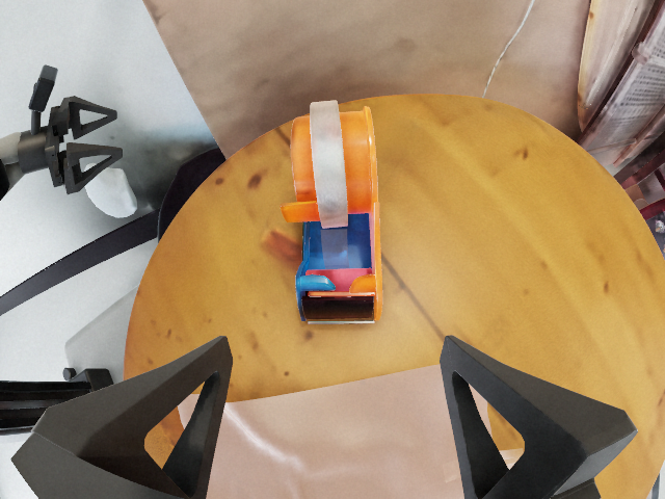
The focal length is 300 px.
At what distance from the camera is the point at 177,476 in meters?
0.071

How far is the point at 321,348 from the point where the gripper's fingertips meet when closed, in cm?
12.2

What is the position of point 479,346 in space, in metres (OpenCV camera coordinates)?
(0.121, 0.080, 0.218)

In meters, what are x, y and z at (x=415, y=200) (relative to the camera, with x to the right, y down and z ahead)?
(0.074, -0.044, 0.261)

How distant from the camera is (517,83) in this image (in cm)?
55.5

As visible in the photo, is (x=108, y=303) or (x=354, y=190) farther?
(x=108, y=303)

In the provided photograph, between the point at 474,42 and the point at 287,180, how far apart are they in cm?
48.3

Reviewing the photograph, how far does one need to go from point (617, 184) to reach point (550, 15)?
0.433 metres

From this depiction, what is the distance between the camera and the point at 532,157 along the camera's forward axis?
27.0 centimetres

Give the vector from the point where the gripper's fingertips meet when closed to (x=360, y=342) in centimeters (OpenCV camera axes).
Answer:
(2.0, 3.3, 11.5)

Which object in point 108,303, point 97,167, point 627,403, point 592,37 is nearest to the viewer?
point 627,403

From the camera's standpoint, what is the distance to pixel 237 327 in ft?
0.774

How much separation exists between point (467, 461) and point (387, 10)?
0.523 meters

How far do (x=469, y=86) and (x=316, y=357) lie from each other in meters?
0.624

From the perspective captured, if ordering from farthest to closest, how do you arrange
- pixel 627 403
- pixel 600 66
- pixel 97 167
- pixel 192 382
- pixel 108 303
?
pixel 108 303 → pixel 600 66 → pixel 97 167 → pixel 627 403 → pixel 192 382

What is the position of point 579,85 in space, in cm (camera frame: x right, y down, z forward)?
(66.5, -44.1, 53.1)

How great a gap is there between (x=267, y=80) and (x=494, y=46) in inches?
17.78

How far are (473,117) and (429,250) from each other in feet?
0.560

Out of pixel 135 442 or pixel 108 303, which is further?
pixel 108 303

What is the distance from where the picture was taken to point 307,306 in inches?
8.05

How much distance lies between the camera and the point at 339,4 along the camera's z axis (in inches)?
13.16

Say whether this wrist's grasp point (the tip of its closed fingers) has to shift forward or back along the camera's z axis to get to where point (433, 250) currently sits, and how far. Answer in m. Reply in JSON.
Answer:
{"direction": "forward", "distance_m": 0.134}

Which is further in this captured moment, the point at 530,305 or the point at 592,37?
the point at 592,37

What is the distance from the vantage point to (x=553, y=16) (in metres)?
0.374

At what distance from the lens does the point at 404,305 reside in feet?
0.767

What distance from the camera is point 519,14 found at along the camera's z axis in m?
0.375

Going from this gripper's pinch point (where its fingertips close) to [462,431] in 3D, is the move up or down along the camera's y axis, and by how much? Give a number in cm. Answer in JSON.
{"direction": "down", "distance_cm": 2.3}
